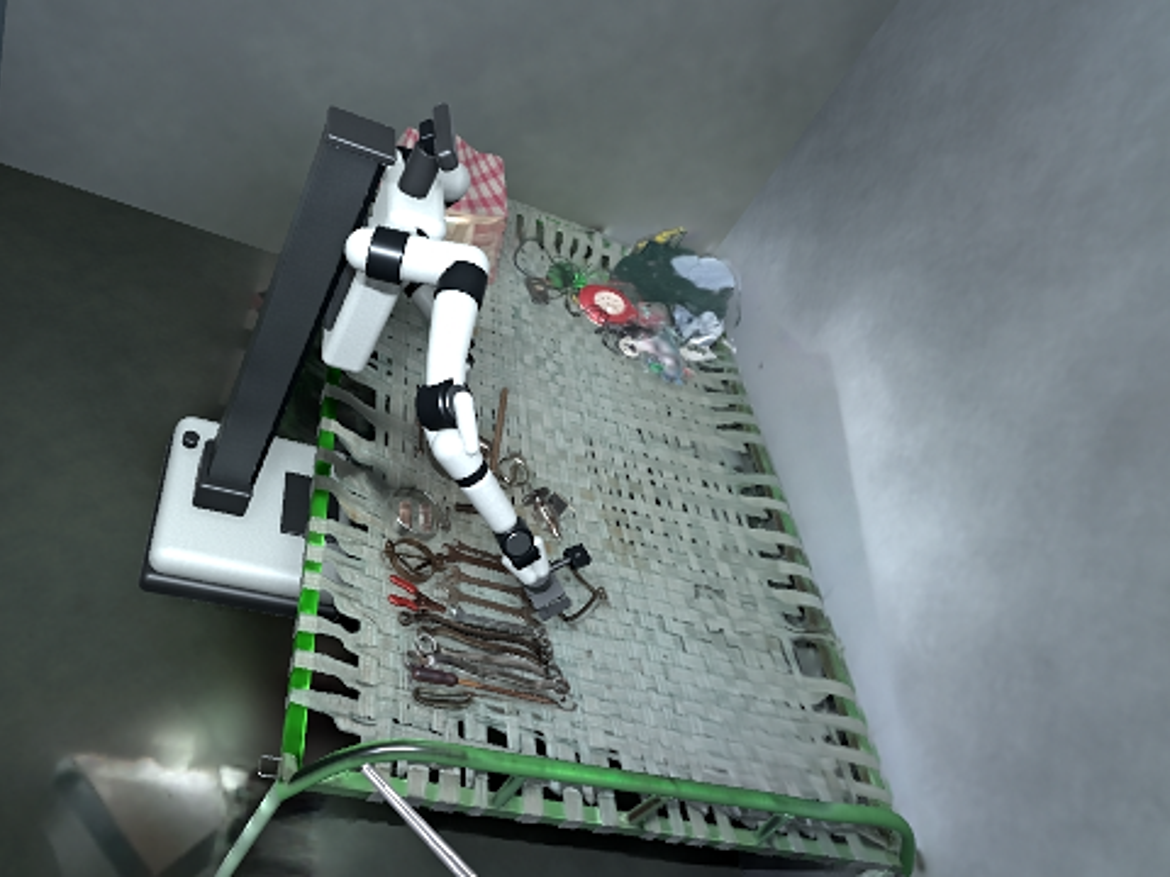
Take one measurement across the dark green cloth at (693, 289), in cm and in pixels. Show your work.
True span ≈ 38.4 cm
Edges: (642, 239), (722, 318)
Apparent span = √((722 − 642)² + (318 − 239)²) = 112 px
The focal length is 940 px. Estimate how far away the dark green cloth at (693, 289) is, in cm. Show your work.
Depth = focal length × true span / apparent span = 940 × 38.4 / 112 = 322.3 cm
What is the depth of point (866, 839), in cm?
194.9
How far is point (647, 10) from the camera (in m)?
2.81
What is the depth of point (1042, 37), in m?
2.25
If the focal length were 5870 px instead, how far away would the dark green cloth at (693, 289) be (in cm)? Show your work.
Depth = focal length × true span / apparent span = 5870 × 38.4 / 112 = 2012.6 cm
